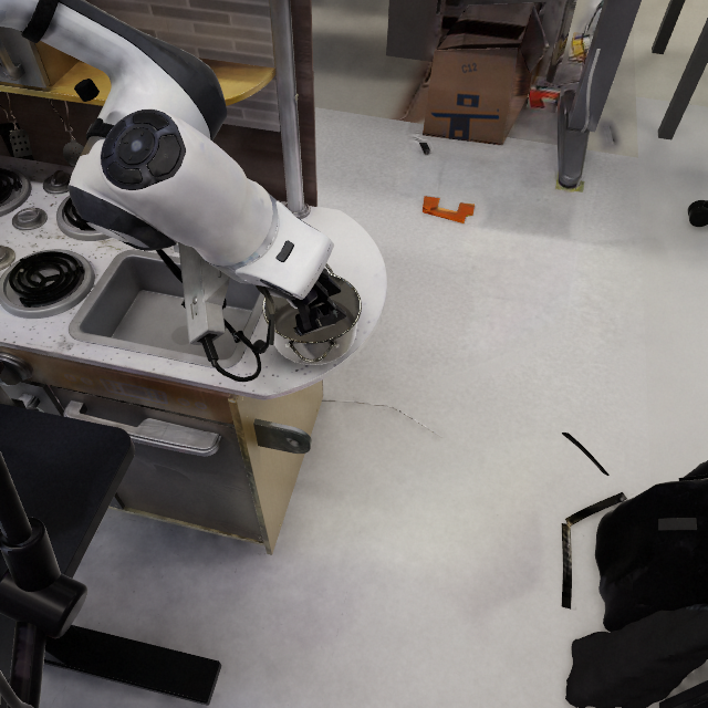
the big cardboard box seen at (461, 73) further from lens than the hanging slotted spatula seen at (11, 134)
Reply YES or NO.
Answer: YES
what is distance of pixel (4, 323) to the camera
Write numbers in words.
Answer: eighty-nine centimetres
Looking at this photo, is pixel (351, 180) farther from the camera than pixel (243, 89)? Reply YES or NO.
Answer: YES
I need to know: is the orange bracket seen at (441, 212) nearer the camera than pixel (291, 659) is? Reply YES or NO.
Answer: NO
